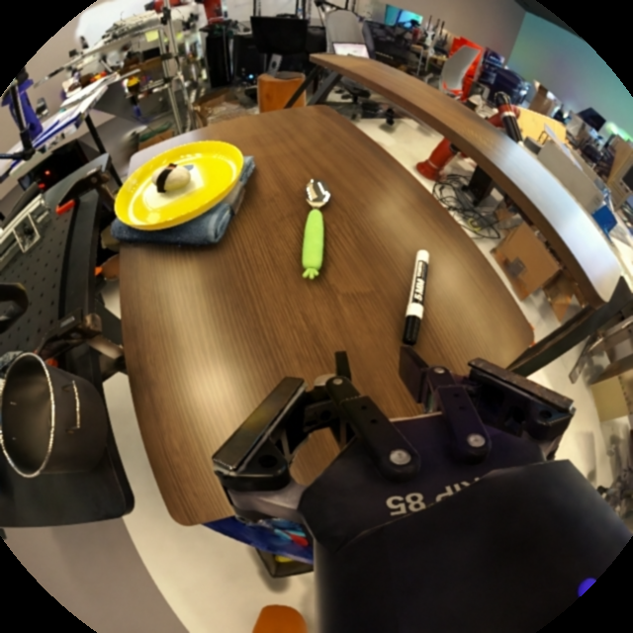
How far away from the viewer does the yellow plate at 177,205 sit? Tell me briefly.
It's roughly 27.3 centimetres from the lens.
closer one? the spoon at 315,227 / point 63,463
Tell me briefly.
That would be point 63,463.
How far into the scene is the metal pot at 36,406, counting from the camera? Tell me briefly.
The depth is 13.7 centimetres.
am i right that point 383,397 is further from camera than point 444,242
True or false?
False
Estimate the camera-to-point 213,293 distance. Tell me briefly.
Roughly 25.7 centimetres.
